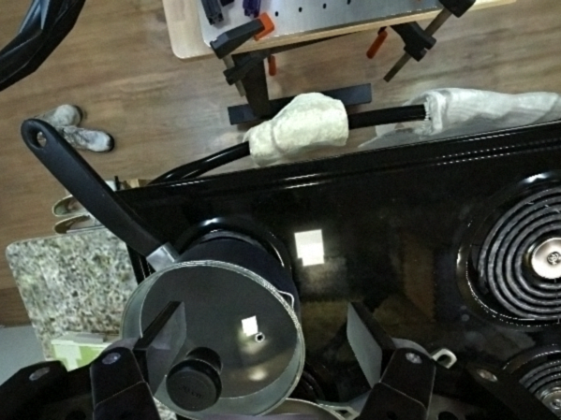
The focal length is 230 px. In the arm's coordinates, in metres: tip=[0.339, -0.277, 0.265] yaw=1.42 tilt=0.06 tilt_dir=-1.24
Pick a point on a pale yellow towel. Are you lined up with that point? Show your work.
Pale yellow towel: at (329, 124)
Spot straight below the gripper: (276, 229)
Offset right in the picture ≈ 0.081 m
Offset up in the picture ≈ 0.155 m
Picture right, in the arm's axes = (cos(yaw), sin(yaw)) = (cos(1.42), sin(1.42)) = (0.150, 0.989)
Picture up, in the arm's axes = (-sin(yaw), cos(yaw)) = (-0.989, 0.150)
Move = offset right × picture right + offset up × picture up = 0.081 × (0.150, 0.989) + 0.155 × (-0.989, 0.150) = (-0.141, 0.103) m
Target = tip + move = (0.339, -0.277) + (-0.141, 0.103) = (0.198, -0.174) m
Length of the move = √((-0.141)² + 0.103²) = 0.175 m
Lined up (within 0.02 m)? 0.175 ≥ 0.02, so no
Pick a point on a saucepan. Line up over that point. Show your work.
Saucepan: at (119, 218)
Spot straight below the gripper: (276, 229)
Offset right in the picture ≈ -0.161 m
Offset up in the picture ≈ 0.033 m
Picture right, in the arm's axes = (cos(yaw), sin(yaw)) = (cos(1.42), sin(1.42)) = (0.150, 0.989)
Picture up, in the arm's axes = (-sin(yaw), cos(yaw)) = (-0.989, 0.150)
Move = offset right × picture right + offset up × picture up = -0.161 × (0.150, 0.989) + 0.033 × (-0.989, 0.150) = (-0.057, -0.154) m
Target = tip + move = (0.339, -0.277) + (-0.057, -0.154) = (0.282, -0.431) m
Length of the move = √((-0.057)² + (-0.154)²) = 0.164 m
Lined up already (within 0.02 m)? 0.164 ≥ 0.02, so no
